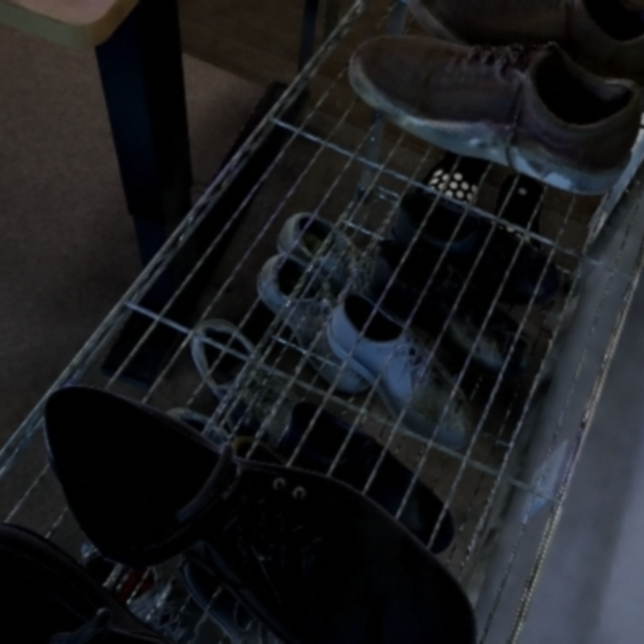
Give me a length estimate for the brown shoe at [524, 92]. Measure in inches.
=> ~11 inches
How much is the width of the brown shoe at [524, 92] (inches)?
=> ~4 inches
For this image, determine the depth of the brown shoe at [524, 92]. Measure in inches.
=> ~27 inches
